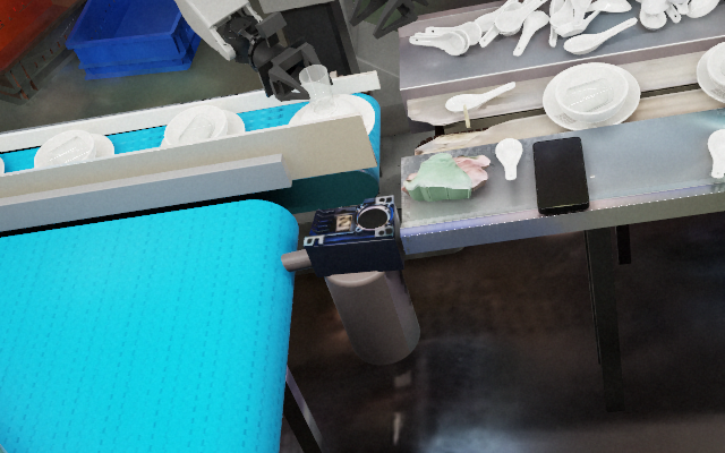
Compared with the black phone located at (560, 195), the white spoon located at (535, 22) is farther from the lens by 0.29 metres.
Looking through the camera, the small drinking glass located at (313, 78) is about 1.69 metres away.
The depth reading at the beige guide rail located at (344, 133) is 1.61 metres.
